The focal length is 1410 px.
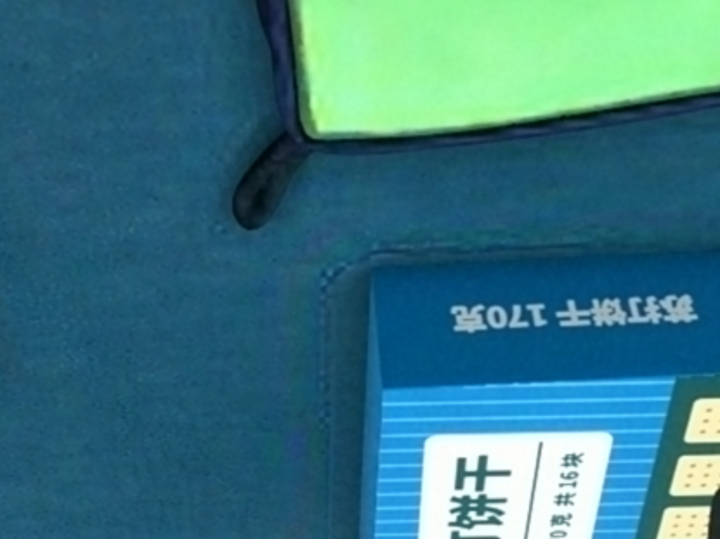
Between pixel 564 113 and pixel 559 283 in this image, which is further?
pixel 559 283

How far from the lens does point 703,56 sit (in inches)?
16.77

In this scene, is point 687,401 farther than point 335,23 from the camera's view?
Yes

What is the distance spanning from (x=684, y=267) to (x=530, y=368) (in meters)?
0.072

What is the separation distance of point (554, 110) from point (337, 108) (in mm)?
66

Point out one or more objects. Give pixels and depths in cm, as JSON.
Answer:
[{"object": "blue cookie box", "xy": [505, 512], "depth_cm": 50.2}]

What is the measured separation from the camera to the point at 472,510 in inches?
19.68

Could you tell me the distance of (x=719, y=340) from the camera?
1.532ft

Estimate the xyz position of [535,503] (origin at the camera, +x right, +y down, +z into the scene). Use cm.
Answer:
(6.1, 8.2, 49.9)

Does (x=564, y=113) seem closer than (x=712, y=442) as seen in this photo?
Yes

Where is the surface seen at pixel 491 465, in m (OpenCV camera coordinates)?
(0.045, 0.067, 0.483)

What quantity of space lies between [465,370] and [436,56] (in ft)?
0.339

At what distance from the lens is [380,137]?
0.442m

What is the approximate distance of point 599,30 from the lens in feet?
1.367

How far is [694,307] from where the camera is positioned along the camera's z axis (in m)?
0.478

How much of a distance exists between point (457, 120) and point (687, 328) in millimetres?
107

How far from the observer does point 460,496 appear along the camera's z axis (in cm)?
49.4

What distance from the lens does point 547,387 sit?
45.6cm
